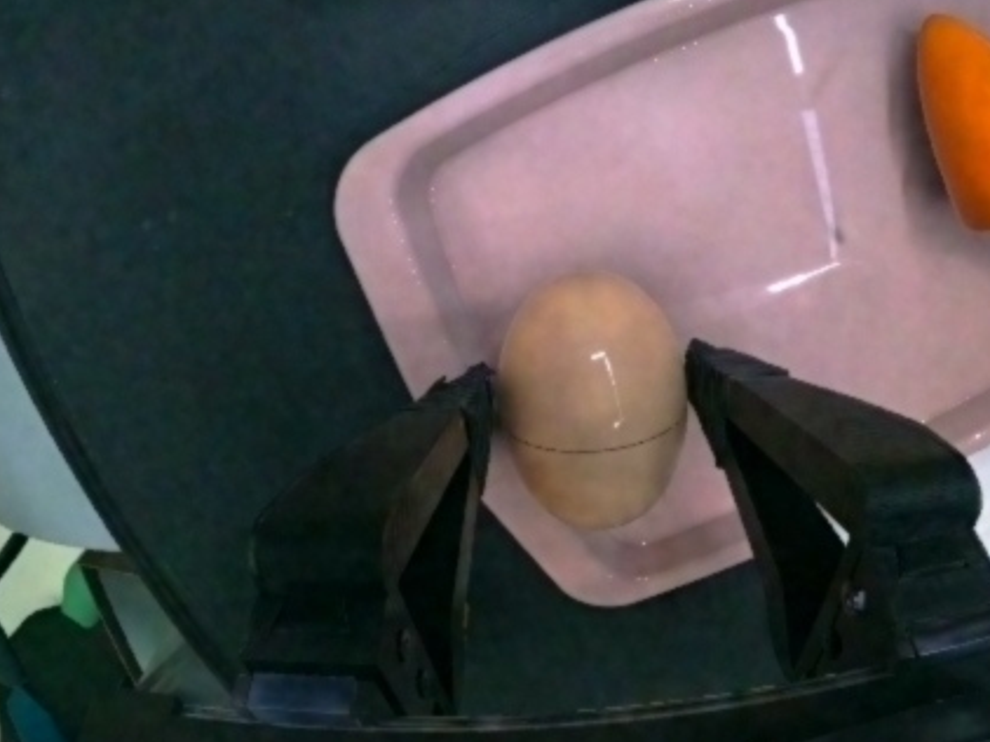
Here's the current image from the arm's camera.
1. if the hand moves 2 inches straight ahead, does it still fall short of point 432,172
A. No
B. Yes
A
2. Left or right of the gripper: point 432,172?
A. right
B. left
B
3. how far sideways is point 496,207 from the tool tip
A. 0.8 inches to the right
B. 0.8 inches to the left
B
